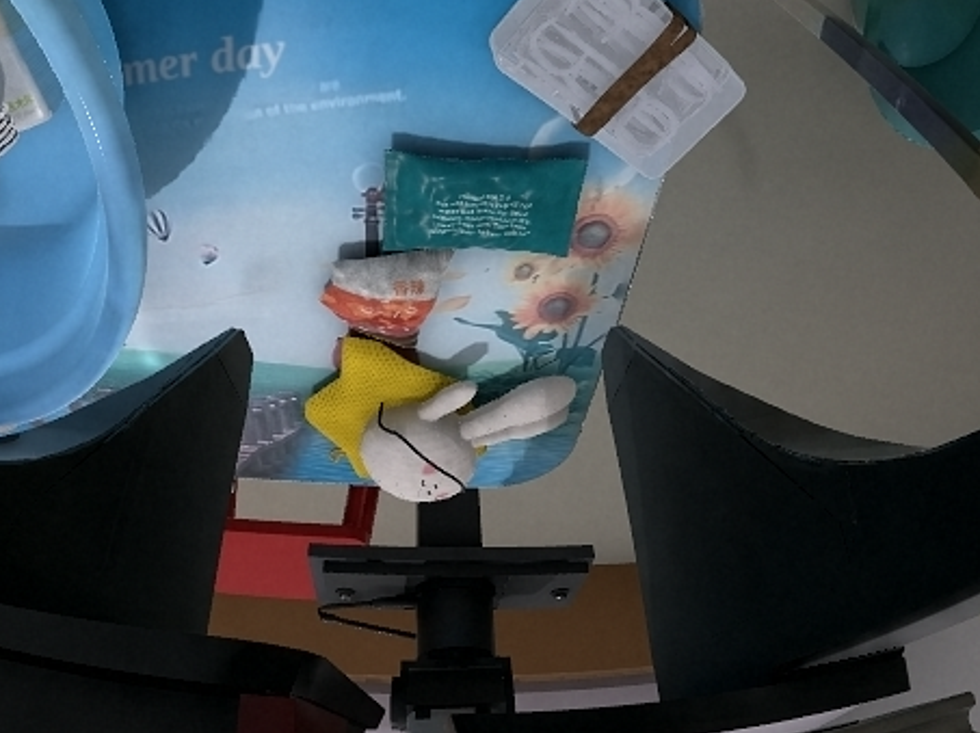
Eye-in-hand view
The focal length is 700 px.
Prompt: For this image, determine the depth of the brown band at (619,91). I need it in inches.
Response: 9.2 inches

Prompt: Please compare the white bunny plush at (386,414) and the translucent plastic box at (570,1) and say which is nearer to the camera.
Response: the translucent plastic box

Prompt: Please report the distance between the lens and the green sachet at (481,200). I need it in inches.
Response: 11.1 inches

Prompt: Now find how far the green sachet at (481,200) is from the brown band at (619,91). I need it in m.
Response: 0.074 meters

